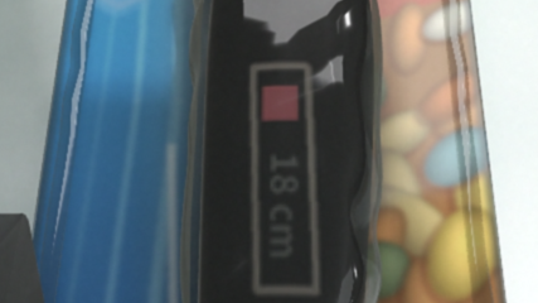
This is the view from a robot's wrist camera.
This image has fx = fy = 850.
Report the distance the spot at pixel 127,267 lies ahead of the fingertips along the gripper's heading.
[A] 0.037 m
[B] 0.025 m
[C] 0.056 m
[A]

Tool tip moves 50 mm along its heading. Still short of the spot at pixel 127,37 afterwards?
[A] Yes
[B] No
[A]

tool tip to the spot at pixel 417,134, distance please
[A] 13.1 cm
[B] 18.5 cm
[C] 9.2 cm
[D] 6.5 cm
[D]

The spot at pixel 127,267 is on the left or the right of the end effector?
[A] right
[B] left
[B]

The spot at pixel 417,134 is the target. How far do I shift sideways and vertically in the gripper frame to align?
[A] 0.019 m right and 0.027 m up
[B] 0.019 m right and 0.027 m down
[B]

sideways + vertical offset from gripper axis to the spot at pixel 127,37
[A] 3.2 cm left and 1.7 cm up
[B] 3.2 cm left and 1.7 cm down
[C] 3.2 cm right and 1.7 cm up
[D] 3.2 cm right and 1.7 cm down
[B]

